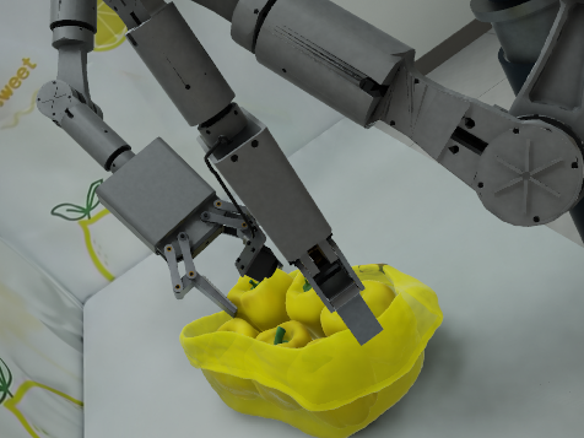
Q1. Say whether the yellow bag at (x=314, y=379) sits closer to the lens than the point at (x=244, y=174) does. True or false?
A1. false

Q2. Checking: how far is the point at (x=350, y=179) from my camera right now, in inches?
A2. Close to 42 inches.

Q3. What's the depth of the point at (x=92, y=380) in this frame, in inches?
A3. 39 inches, roughly.

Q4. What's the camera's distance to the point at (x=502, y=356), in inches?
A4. 25 inches or so.

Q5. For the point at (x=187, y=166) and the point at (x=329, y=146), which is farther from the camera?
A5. Probably the point at (x=329, y=146).

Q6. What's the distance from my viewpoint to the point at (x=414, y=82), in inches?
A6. About 17 inches from the camera.

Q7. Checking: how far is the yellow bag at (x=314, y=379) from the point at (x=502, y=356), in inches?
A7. I get 7 inches.

